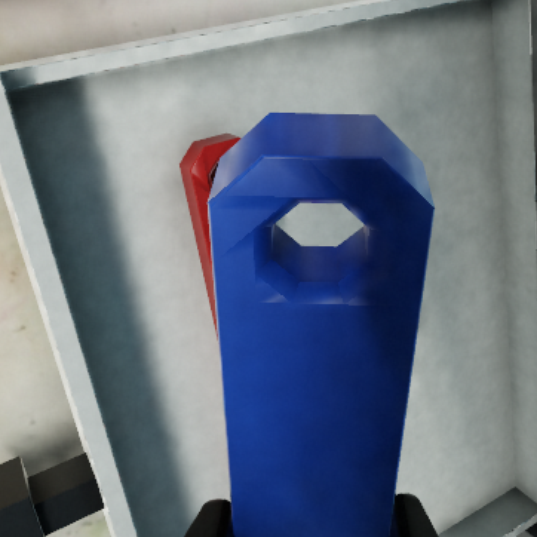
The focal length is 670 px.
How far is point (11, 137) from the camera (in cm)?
13.2
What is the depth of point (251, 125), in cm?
18.5
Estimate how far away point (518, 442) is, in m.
0.272
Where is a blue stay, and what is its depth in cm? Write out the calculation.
Position in the image: (303, 368)
Endpoints: (218, 339), (416, 339)
Size in pixels = 416 - 218 = 198 px
Actual size ≈ 2.0 cm
Distance from the camera = focal length * actual size / size in pixels = 670 * 2.0 / 198 = 6.8 cm
